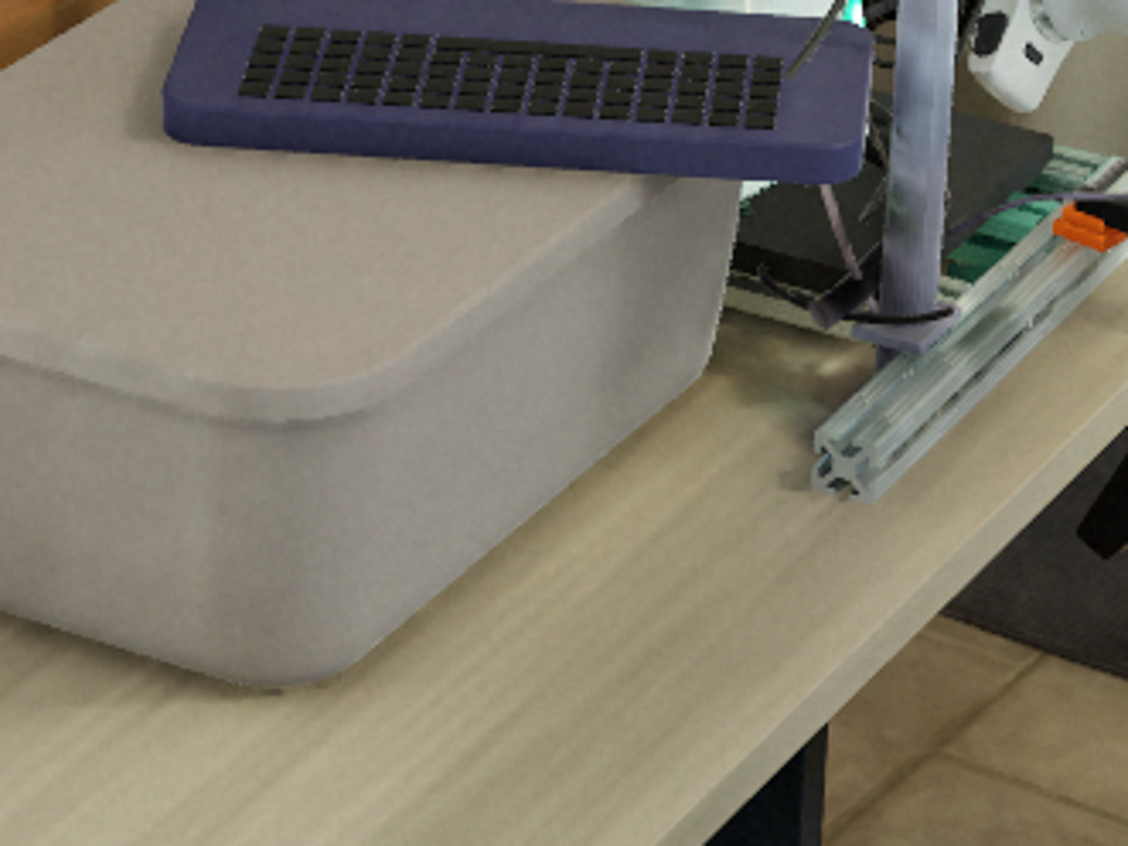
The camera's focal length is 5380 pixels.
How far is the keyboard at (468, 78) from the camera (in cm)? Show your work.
True size ~ 37.3 cm
Opposite edges: (174, 60), (868, 104)
Size in the image = sqrt((868 - 174)**2 + (104 - 60)**2) = 695 px
Distance from the camera = focal length * true size / size in the image = 5380 * 37.3 / 695 = 288.7 cm
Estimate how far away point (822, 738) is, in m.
3.508
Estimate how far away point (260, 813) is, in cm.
262.8
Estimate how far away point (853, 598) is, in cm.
284.3
